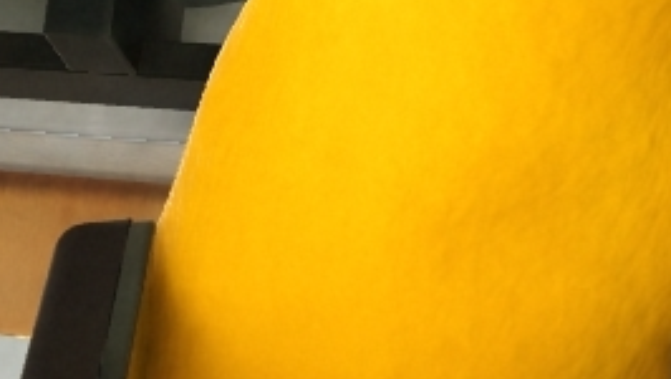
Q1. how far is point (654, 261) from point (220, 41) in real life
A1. 5.7 inches

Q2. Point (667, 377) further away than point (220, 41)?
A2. no

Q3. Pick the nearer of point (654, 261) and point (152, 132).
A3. point (654, 261)

